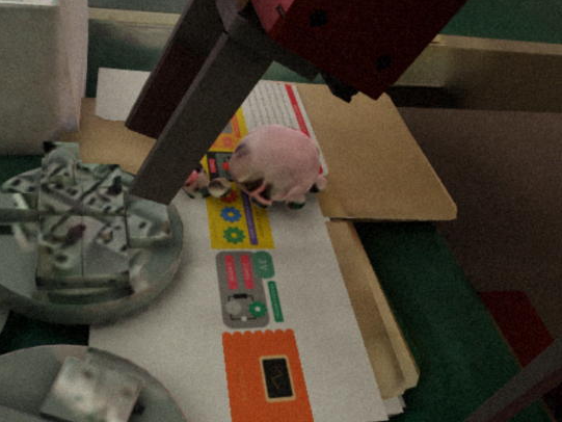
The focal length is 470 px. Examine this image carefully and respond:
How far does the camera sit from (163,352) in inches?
9.52

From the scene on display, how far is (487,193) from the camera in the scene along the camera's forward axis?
5.545 ft

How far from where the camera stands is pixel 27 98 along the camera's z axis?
31.0cm

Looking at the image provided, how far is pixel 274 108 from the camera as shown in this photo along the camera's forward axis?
417 millimetres

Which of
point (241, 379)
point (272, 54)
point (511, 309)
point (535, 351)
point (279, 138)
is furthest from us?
point (511, 309)

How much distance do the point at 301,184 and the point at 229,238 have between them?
0.061 metres

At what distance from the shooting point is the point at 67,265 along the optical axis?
0.228 meters

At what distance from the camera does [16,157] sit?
0.342 metres

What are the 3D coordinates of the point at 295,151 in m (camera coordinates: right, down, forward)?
(0.010, -0.040, 0.322)

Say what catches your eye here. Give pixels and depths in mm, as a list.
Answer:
- pink plush toy [255, 158]: 315 mm
- grey round disc [58, 219]: 248 mm

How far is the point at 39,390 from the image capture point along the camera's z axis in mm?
185

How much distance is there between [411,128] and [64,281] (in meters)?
1.810

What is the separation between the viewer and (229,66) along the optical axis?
181 millimetres

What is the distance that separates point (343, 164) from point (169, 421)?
249 mm

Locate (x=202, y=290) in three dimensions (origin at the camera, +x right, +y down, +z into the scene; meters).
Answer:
(-0.046, 0.046, 0.273)

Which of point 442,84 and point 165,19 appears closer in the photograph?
point 165,19

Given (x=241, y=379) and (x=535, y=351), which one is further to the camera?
(x=535, y=351)

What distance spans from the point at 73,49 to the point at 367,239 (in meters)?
0.249
